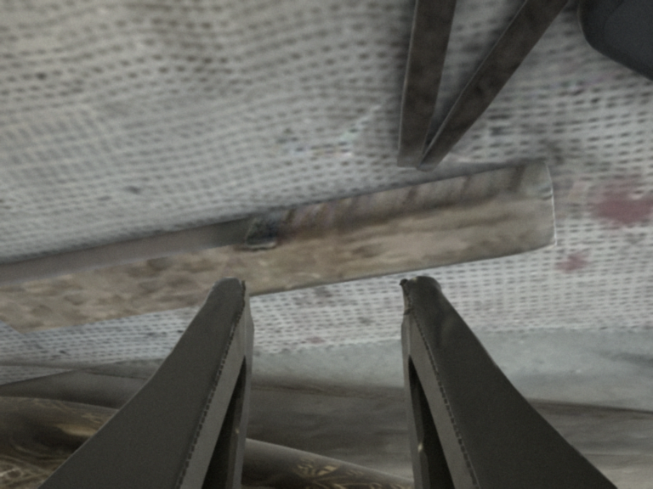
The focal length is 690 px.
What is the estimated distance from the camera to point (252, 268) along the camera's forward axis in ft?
0.81

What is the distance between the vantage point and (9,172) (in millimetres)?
223

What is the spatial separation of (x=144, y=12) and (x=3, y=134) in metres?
0.07

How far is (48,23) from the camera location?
0.17 meters

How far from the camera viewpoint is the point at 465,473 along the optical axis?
73mm

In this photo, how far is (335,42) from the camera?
179mm

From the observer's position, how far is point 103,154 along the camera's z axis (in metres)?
0.22

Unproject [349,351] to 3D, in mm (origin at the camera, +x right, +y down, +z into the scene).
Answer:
(11, 52, 332)

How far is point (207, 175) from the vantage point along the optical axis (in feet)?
0.73

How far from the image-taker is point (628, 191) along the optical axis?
229mm

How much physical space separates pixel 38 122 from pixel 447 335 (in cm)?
15.7

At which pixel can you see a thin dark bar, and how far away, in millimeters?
(427, 59), 170 millimeters

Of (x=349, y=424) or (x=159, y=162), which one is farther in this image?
(x=349, y=424)

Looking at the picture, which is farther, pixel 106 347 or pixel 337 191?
pixel 106 347

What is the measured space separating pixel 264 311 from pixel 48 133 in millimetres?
124

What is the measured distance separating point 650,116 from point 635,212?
0.157 feet

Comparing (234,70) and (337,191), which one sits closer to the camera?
(234,70)

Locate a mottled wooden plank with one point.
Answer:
(428, 210)

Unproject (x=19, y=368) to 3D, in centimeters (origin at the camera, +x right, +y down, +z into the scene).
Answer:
(-15.6, 6.3, 35.0)
